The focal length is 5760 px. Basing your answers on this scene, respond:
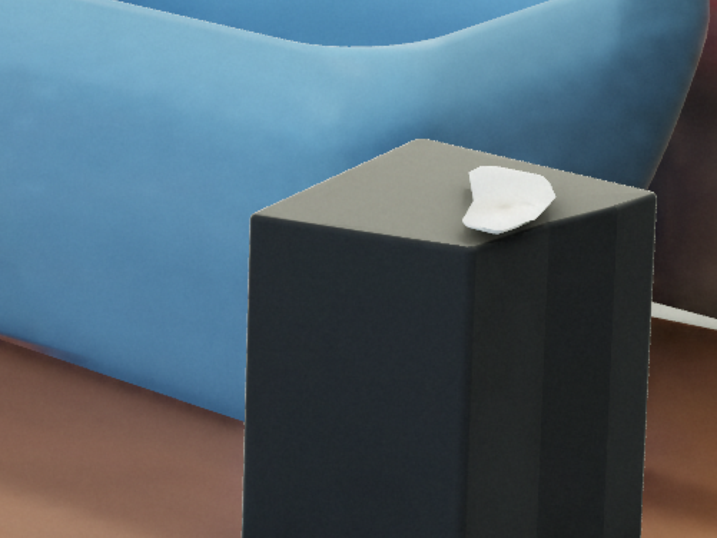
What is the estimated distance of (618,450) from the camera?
6.682 ft

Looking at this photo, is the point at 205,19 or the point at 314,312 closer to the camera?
the point at 314,312

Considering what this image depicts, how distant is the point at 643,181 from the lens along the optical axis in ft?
7.403

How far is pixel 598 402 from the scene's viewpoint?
202.2 cm

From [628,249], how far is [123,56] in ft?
0.830

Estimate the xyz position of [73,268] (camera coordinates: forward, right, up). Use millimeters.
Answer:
(2248, -111, 0)

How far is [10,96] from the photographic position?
2228 mm

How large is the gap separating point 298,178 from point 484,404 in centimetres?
18.1

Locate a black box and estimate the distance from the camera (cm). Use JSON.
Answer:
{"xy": [375, 314], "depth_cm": 196.9}

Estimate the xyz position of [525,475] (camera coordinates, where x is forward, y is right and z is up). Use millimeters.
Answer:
(2000, 58, -72)

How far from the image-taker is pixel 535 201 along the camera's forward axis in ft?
6.496

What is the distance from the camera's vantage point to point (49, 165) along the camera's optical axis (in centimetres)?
222.7

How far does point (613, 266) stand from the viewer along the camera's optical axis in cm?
201.1

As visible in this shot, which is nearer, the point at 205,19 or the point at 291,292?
the point at 291,292

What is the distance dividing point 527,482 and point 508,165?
0.124 metres

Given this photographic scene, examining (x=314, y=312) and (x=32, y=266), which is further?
(x=32, y=266)

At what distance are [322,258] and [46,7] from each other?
277 millimetres

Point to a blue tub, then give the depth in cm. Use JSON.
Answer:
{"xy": [140, 26], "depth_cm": 217.1}

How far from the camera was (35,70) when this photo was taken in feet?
7.256
